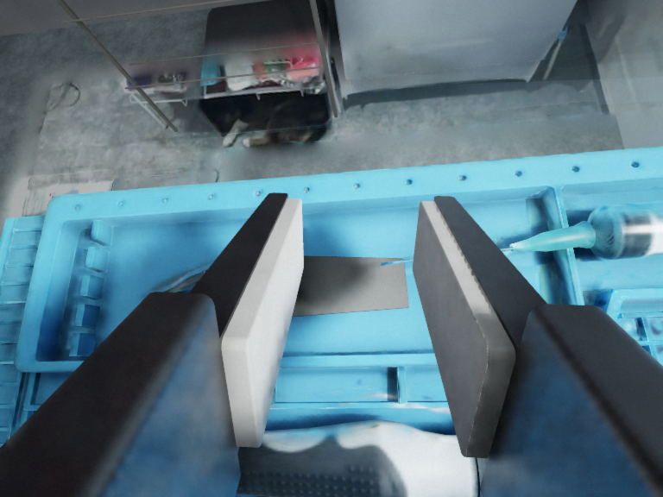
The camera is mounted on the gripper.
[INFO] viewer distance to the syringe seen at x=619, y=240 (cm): 10
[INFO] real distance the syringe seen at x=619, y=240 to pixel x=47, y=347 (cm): 16
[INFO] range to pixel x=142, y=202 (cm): 12
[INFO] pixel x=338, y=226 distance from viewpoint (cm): 12
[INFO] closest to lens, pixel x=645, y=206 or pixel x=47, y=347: pixel x=645, y=206
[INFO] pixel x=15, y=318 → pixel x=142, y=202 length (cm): 6
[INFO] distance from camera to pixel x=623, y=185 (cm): 11
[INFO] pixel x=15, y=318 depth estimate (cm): 13
